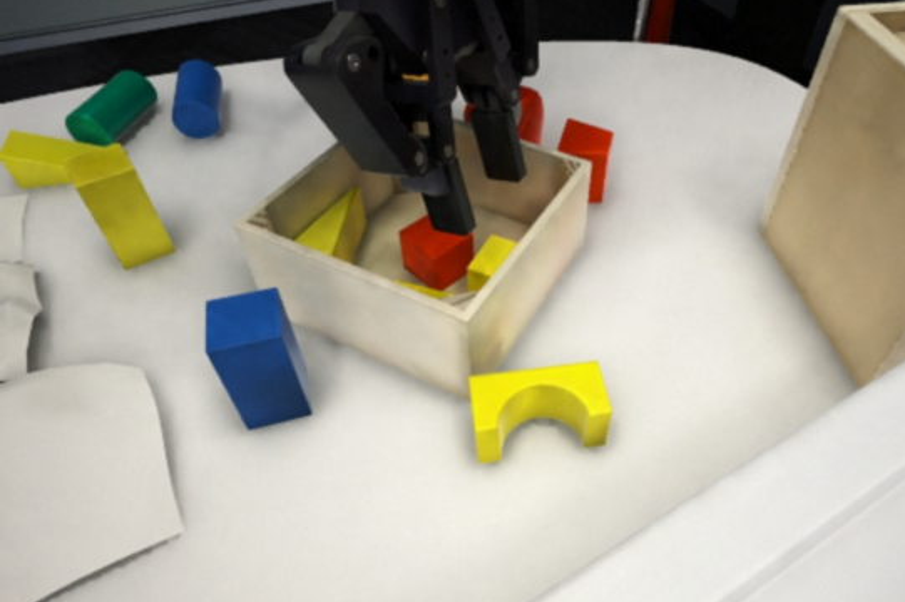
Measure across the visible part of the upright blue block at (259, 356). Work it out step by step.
True size: about 3.7 cm
Edges: (217, 373), (297, 343)
Apparent size = sqrt((297 - 217)^2 + (373 - 343)^2) = 85 px
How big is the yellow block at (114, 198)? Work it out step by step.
True size: about 6.6 cm
Edges: (90, 150), (147, 262)
Apparent size = sqrt((147 - 90)^2 + (262 - 150)^2) = 126 px
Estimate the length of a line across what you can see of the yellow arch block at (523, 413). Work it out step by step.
True size: about 6.0 cm
Edges: (473, 420), (610, 403)
Apparent size = sqrt((610 - 473)^2 + (420 - 403)^2) = 138 px
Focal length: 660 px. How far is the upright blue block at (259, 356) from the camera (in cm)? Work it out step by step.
Depth = focal length * true size / apparent size = 660 * 3.7 / 85 = 28.7 cm
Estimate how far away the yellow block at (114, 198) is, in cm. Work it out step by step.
Depth = focal length * true size / apparent size = 660 * 6.6 / 126 = 34.6 cm
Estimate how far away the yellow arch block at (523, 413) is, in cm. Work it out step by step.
Depth = focal length * true size / apparent size = 660 * 6.0 / 138 = 28.7 cm
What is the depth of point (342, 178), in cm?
37.3
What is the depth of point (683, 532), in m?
0.16
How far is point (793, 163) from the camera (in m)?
0.37
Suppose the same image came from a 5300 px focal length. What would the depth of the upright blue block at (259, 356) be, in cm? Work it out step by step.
Depth = focal length * true size / apparent size = 5300 * 3.7 / 85 = 230.7 cm
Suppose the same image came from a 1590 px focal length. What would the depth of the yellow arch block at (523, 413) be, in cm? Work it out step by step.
Depth = focal length * true size / apparent size = 1590 * 6.0 / 138 = 69.1 cm
